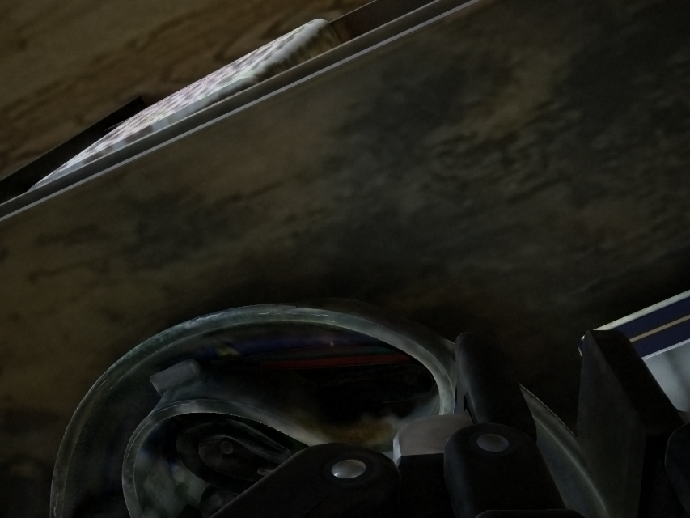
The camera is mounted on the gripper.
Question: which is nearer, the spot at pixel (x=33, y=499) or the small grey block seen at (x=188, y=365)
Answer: The small grey block seen at (x=188, y=365)

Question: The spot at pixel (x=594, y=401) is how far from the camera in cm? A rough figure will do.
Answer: 16 centimeters

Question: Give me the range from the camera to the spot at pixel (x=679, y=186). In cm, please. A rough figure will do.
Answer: 38 centimeters

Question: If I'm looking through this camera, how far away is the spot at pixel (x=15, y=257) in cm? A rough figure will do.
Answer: 46 centimeters

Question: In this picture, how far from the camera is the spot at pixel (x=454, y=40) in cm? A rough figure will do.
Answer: 38 centimeters

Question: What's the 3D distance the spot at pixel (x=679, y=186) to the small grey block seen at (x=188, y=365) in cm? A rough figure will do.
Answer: 22 centimeters

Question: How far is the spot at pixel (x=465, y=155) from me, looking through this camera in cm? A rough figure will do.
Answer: 39 centimeters

